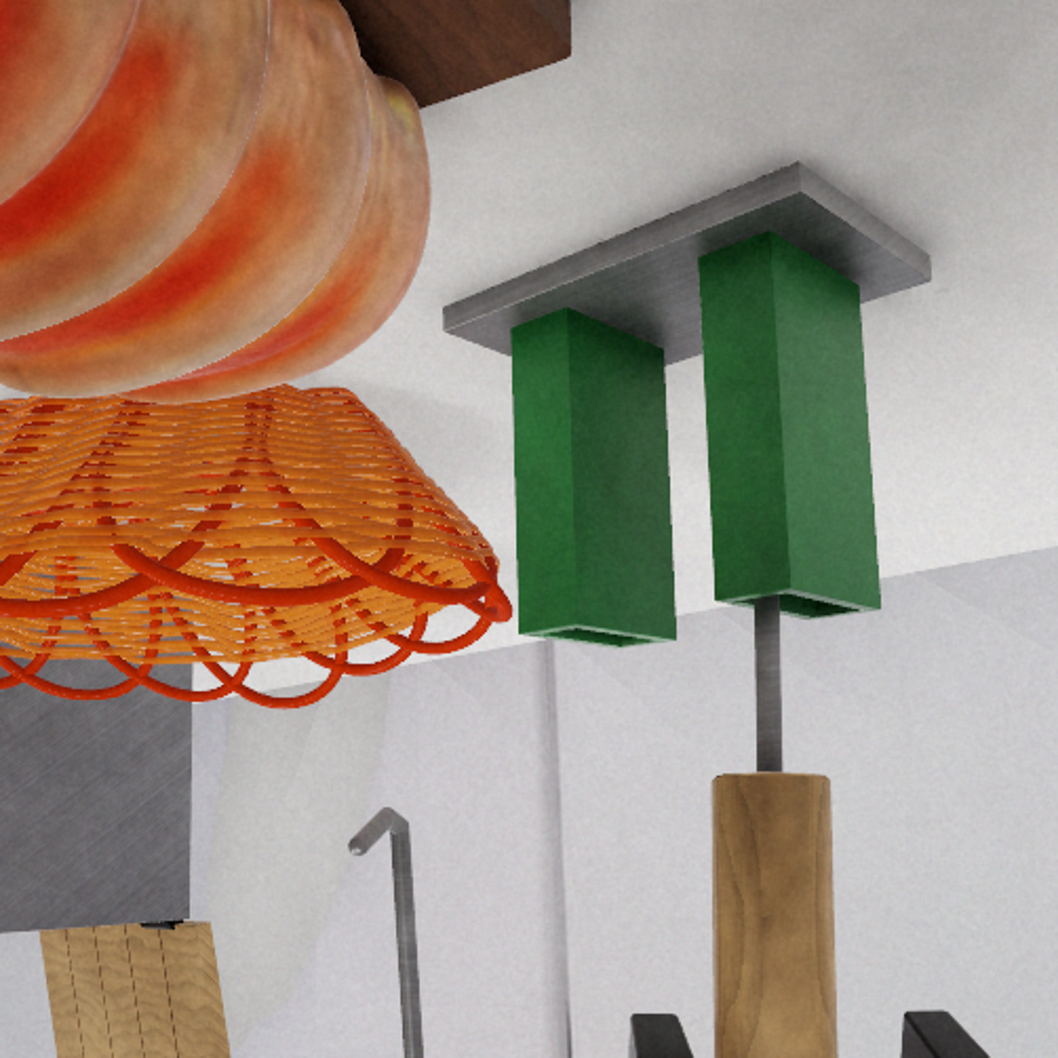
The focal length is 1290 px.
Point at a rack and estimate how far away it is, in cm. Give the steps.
Position in the image: (793, 508)
Edges: (667, 215), (762, 596)
Size in pixels = √((762 - 667)² + (596 - 215)²) = 393 px
Physical size ≈ 6.3 cm
Depth = focal length × physical size / size in pixels = 1290 × 6.3 / 393 = 20.7 cm
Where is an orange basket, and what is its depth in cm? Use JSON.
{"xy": [98, 468], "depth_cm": 24.0}
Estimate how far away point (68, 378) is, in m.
0.139
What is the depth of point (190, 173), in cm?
11.2
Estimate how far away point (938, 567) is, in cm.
50.5
